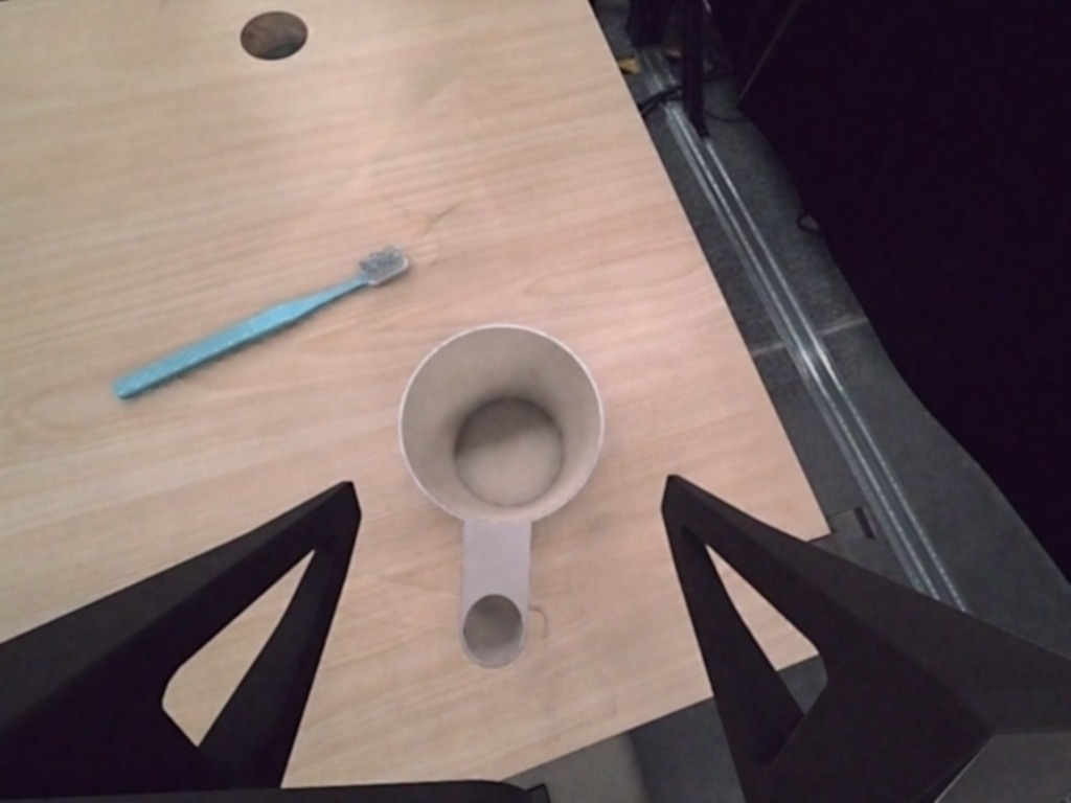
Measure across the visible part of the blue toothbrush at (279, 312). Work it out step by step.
Real size ≈ 18.4 cm
Edge pixels: (112, 389), (402, 256)
Apparent size = √((402 - 112)² + (389 - 256)²) = 319 px
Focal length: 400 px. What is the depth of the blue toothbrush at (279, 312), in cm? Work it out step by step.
Depth = focal length · real size / apparent size = 400 · 18.4 / 319 = 23.1 cm
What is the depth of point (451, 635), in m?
0.212
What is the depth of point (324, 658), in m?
0.207
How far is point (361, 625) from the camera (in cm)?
21.2
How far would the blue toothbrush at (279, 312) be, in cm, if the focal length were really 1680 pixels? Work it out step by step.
Depth = focal length · real size / apparent size = 1680 · 18.4 / 319 = 96.9 cm
